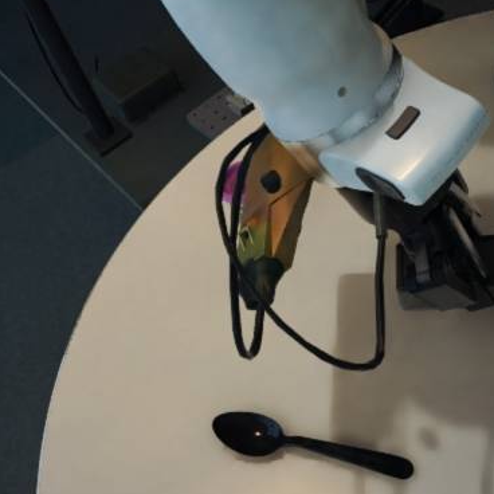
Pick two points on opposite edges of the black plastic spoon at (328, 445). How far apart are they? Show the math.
Physical span ≈ 14.7 cm
Edge pixels: (212, 428), (401, 456)
Span in pixels = √((401 - 212)² + (456 - 428)²) = 191 px
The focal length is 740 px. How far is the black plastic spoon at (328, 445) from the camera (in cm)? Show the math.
Depth = focal length · physical span / span in pixels = 740 · 14.7 / 191 = 57.0 cm
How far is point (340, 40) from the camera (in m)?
0.39
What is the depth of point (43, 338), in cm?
221.8
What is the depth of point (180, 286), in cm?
71.0
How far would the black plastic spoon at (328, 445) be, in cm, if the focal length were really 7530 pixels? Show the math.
Depth = focal length · physical span / span in pixels = 7530 · 14.7 / 191 = 579.5 cm
